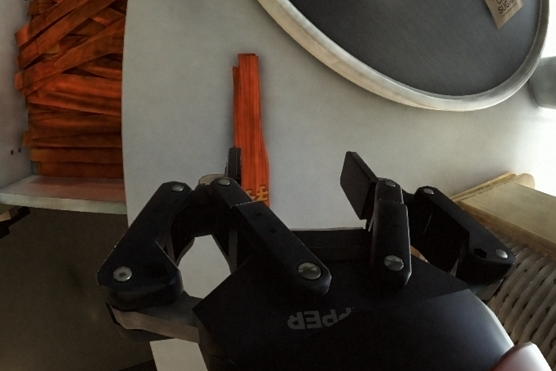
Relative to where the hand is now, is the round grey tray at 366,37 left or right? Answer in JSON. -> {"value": "right"}
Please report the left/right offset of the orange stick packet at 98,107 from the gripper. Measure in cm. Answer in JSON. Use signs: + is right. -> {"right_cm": -22.1}
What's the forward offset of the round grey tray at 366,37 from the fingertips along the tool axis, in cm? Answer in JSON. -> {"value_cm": 9.2}
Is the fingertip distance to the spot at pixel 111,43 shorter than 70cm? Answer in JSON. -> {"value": true}
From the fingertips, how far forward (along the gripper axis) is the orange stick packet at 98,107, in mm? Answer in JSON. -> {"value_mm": 207}
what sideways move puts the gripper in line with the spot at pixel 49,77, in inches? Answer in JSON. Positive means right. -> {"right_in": -11.8}
